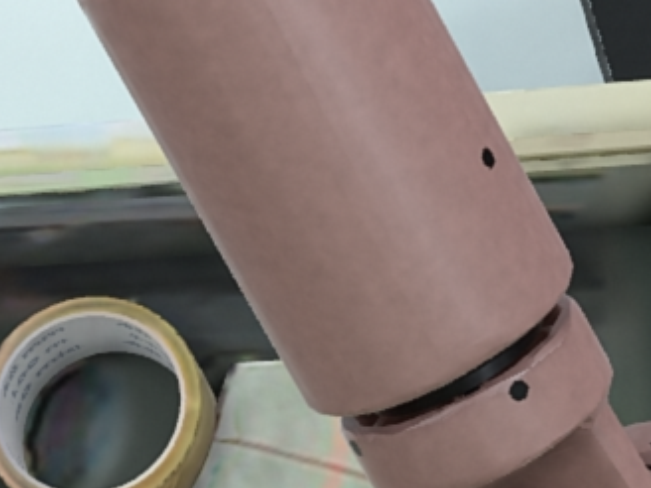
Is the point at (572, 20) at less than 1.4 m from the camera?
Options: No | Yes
No
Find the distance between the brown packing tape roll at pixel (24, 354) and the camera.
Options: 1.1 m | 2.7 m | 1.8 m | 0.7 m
1.8 m
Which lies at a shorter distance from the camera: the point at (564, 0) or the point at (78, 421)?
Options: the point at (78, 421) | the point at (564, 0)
the point at (78, 421)
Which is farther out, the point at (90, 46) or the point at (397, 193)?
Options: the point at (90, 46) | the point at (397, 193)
the point at (90, 46)
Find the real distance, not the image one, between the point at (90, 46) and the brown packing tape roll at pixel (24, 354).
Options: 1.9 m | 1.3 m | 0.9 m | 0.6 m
0.6 m
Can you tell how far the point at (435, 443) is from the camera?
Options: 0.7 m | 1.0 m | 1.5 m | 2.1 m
1.0 m
